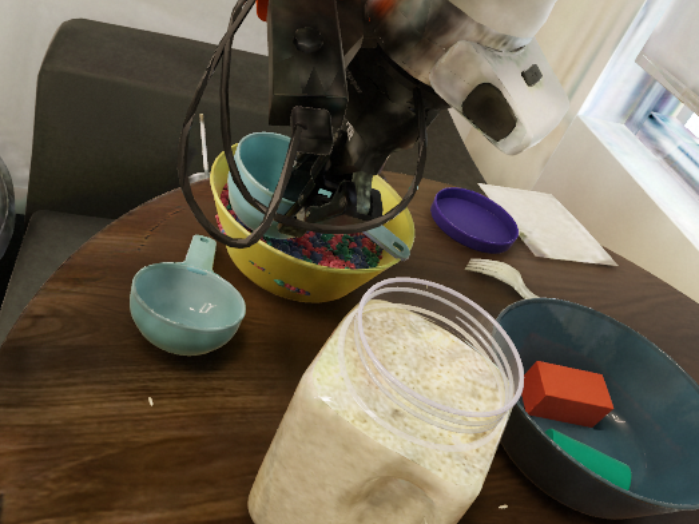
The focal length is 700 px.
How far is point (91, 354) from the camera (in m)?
0.47
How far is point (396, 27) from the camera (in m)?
0.38
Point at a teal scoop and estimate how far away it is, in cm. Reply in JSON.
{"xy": [209, 312], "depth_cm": 52.1}
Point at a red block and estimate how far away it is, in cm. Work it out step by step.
Position in the image: (545, 385)
Edge pixels: (562, 422), (573, 369)
Size in the image = √((573 - 562)² + (422 - 369)²) = 54 px
Physical size ≈ 4.1 cm
Depth = focal length × physical size / size in the image = 700 × 4.1 / 54 = 53.1 cm
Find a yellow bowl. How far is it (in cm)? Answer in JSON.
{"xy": [269, 258], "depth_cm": 51.9}
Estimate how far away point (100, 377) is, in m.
0.46
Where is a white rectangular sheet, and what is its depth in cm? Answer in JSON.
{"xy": [528, 207], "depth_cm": 81.1}
